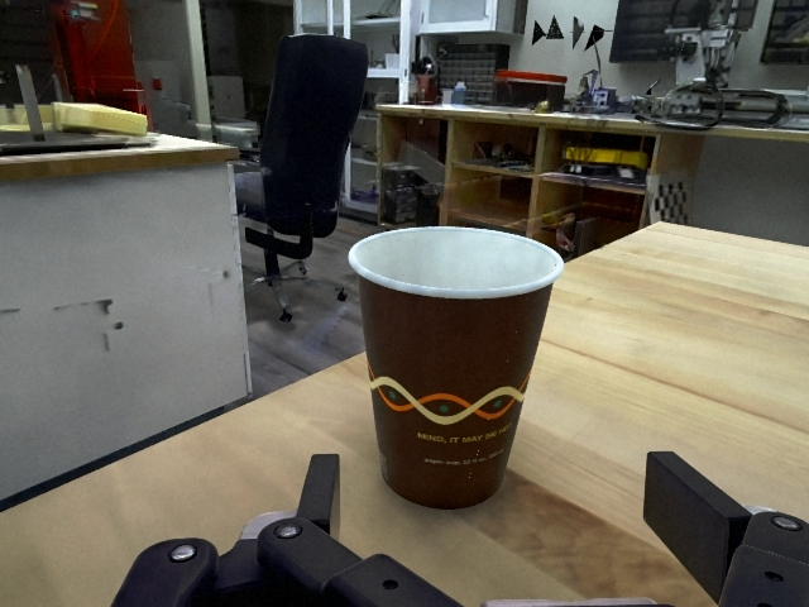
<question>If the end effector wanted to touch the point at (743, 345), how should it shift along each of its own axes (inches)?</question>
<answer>9.3 inches right, 0.7 inches down, 8.9 inches forward</answer>
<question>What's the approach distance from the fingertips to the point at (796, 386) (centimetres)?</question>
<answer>17.0 centimetres</answer>
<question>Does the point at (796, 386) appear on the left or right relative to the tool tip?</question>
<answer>Right</answer>
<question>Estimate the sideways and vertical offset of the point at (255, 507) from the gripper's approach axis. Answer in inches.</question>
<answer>3.4 inches left, 2.0 inches down</answer>
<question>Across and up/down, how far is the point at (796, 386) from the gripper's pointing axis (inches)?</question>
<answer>9.2 inches right, 1.2 inches down</answer>
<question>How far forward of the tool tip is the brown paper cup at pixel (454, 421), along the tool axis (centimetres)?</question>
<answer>4.9 centimetres</answer>
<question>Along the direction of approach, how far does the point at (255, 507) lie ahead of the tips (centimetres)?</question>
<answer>6.8 centimetres</answer>
